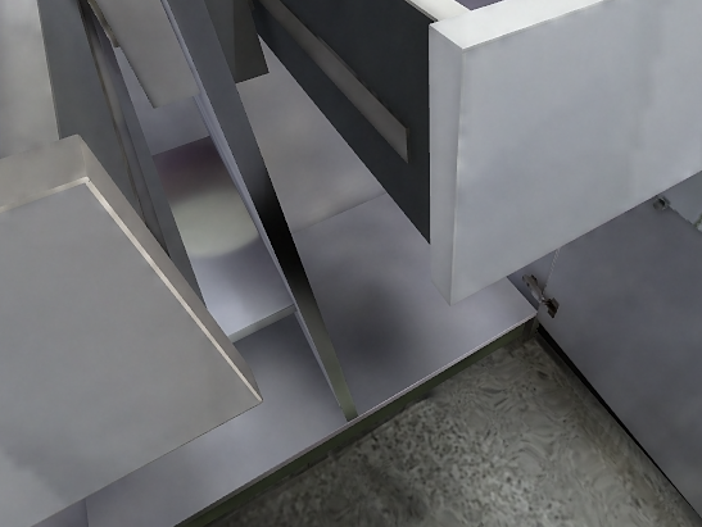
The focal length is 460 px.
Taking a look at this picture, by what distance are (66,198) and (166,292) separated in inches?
1.96

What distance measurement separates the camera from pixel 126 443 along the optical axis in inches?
9.04

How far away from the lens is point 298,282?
59.9 cm

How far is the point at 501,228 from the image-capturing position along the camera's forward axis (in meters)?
0.241

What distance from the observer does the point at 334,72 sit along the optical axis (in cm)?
31.1

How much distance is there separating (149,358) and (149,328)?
0.018 m

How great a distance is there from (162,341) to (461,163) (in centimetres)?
13.9

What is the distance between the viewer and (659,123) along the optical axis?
238 mm

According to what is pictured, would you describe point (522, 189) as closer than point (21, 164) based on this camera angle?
No

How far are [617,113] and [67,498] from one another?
0.324 meters

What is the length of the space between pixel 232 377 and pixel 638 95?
243 millimetres

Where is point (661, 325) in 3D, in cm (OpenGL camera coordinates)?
(51.5, -10.1, -69.6)

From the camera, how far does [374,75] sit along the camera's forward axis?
257mm

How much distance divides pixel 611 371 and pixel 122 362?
0.950 metres

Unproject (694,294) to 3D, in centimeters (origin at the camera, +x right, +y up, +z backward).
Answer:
(50.4, -4.5, -60.7)

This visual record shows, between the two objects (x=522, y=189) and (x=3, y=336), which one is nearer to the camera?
(x=3, y=336)

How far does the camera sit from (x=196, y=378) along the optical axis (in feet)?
0.718

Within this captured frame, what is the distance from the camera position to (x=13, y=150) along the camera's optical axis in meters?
0.158

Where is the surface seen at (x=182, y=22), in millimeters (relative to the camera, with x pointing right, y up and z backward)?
(-114, 172, -339)

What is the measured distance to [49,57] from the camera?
0.660 ft
